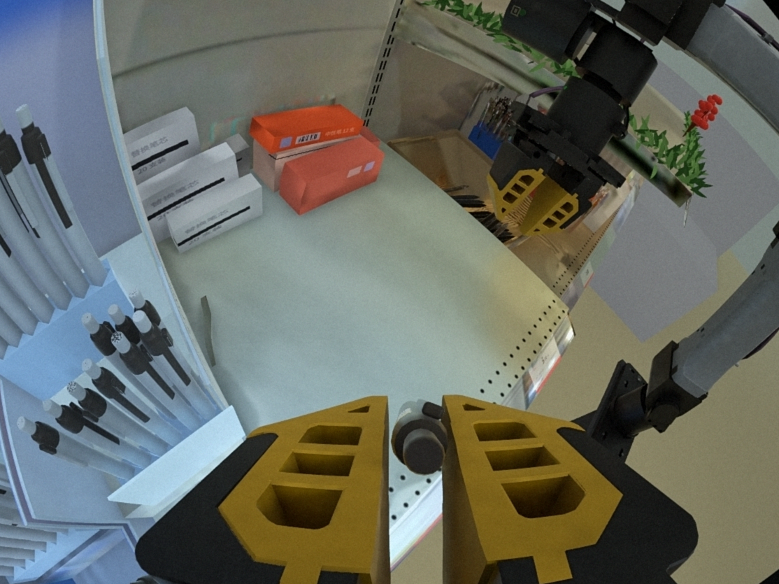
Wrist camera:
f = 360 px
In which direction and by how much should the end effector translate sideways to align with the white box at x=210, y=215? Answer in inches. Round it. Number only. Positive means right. -9
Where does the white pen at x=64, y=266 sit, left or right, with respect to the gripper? left
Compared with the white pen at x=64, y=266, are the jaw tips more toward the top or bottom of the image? bottom
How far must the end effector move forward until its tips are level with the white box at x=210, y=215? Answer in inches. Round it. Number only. 13
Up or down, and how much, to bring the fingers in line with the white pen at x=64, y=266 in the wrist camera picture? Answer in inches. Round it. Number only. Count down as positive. -1
